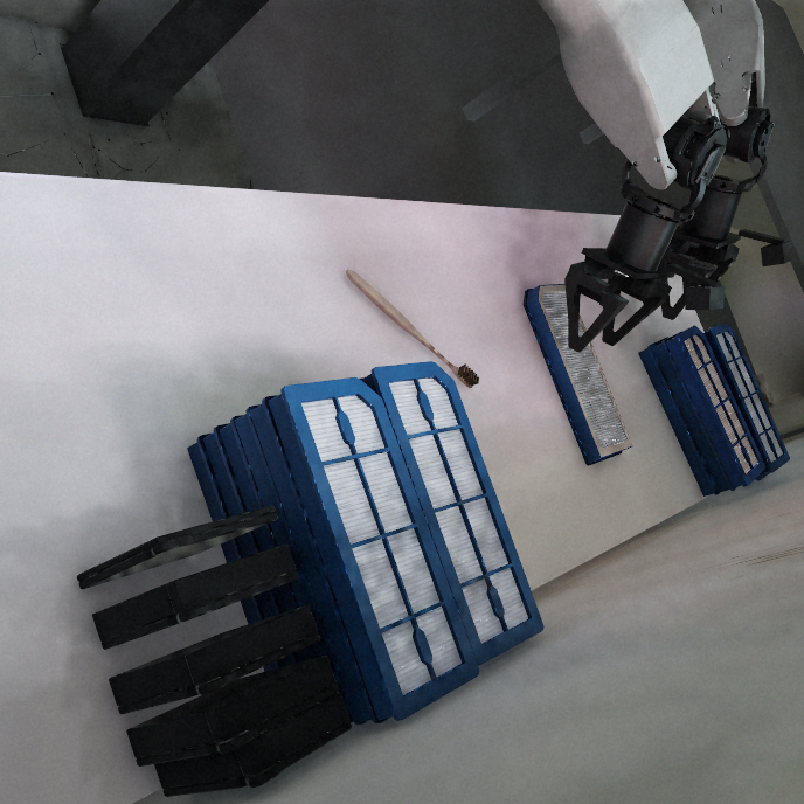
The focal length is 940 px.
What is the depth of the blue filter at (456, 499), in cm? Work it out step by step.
Actual size ≈ 20.7 cm
Edge pixels: (401, 364), (516, 645)
Apparent size = √((516 − 401)² + (645 − 364)²) = 304 px
Distance = focal length × actual size ÷ apparent size = 940 × 20.7 ÷ 304 = 64.0 cm
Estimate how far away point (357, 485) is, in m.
0.584
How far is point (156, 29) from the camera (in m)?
1.275
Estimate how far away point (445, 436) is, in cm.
66.7
